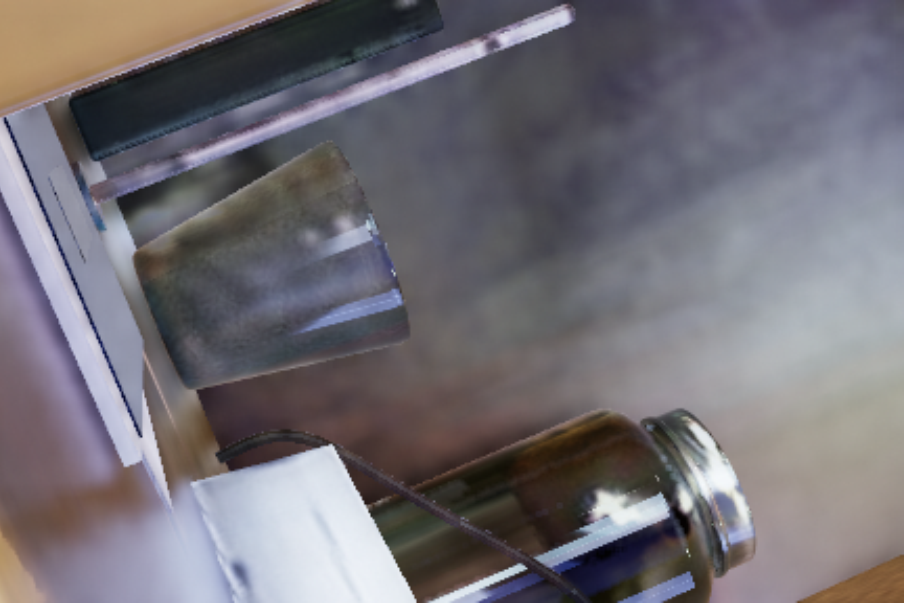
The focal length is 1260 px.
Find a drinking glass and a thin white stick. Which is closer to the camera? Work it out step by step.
Drinking glass: pixel (239, 262), depth ≈ 39.3 cm
Thin white stick: pixel (363, 93), depth ≈ 32.3 cm
Comparison: 32.3 < 39.3
Closer to the camera: thin white stick
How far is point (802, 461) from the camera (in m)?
0.55
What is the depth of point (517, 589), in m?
0.42
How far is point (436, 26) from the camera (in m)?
0.42
